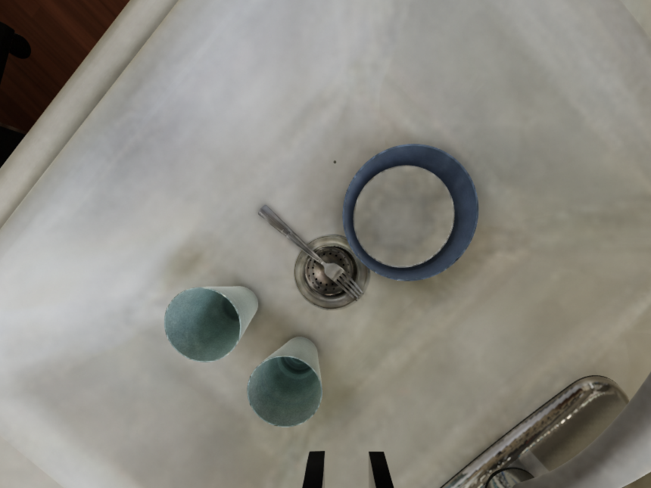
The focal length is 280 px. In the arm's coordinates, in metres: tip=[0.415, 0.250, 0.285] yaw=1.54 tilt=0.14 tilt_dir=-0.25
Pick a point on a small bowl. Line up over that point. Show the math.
Small bowl: at (392, 226)
Where the gripper would land: (344, 306)
Error right in the picture ≈ 0.070 m
Error up in the picture ≈ 0.124 m
Picture right, in the arm's axes = (cos(yaw), sin(yaw)) = (cos(1.54), sin(1.54)) = (0.031, 1.000)
Picture up, in the arm's axes = (-sin(yaw), cos(yaw)) = (-1.000, 0.031)
Move = error right × picture right + error up × picture up = 0.070 × (0.031, 1.000) + 0.124 × (-1.000, 0.031) = (-0.122, 0.074) m
Goal = tip + move = (0.415, 0.250) + (-0.122, 0.074) = (0.293, 0.324) m
Length of the move = √((-0.122)² + 0.074²) = 0.143 m
Lined up before the move (within 0.02 m)? 0.143 ≥ 0.02, so no
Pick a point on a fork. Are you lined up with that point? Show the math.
Fork: at (274, 220)
Where the gripper would land: (344, 306)
Error right in the picture ≈ -0.106 m
Error up in the picture ≈ 0.134 m
Picture right, in the arm's axes = (cos(yaw), sin(yaw)) = (cos(1.54), sin(1.54)) = (0.031, 1.000)
Picture up, in the arm's axes = (-sin(yaw), cos(yaw)) = (-1.000, 0.031)
Move = error right × picture right + error up × picture up = -0.106 × (0.031, 1.000) + 0.134 × (-1.000, 0.031) = (-0.137, -0.102) m
Goal = tip + move = (0.415, 0.250) + (-0.137, -0.102) = (0.278, 0.148) m
Length of the move = √((-0.137)² + (-0.102)²) = 0.171 m
Lined up (within 0.02 m)? 0.171 ≥ 0.02, so no
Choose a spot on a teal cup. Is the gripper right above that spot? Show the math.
Teal cup: at (193, 313)
Where the gripper would land: (344, 306)
Error right in the picture ≈ -0.200 m
Error up in the picture ≈ 0.008 m, ignoring height (the point only appears below the landing spot because of the viewpoint)
Picture right, in the arm's axes = (cos(yaw), sin(yaw)) = (cos(1.54), sin(1.54)) = (0.031, 1.000)
Picture up, in the arm's axes = (-sin(yaw), cos(yaw)) = (-1.000, 0.031)
Move = error right × picture right + error up × picture up = -0.200 × (0.031, 1.000) + 0.008 × (-1.000, 0.031) = (-0.014, -0.200) m
Goal = tip + move = (0.415, 0.250) + (-0.014, -0.200) = (0.401, 0.050) m
Length of the move = √((-0.014)² + (-0.200)²) = 0.200 m
Lined up (within 0.02 m)? 0.200 ≥ 0.02, so no
